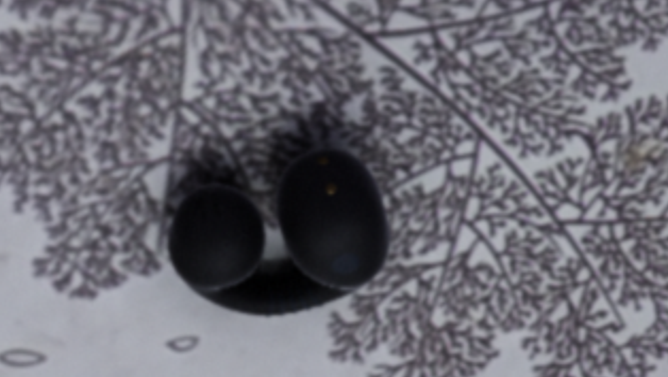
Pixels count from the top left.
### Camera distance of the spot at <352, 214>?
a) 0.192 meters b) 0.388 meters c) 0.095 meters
a

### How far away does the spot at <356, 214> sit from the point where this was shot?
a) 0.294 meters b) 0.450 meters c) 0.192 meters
c

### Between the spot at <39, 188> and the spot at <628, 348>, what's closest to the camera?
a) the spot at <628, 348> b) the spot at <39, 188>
b

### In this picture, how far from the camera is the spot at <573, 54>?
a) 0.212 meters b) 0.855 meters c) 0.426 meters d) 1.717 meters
a

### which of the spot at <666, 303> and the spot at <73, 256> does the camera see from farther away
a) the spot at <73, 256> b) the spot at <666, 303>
b

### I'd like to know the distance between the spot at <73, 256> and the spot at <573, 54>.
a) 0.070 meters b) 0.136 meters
a

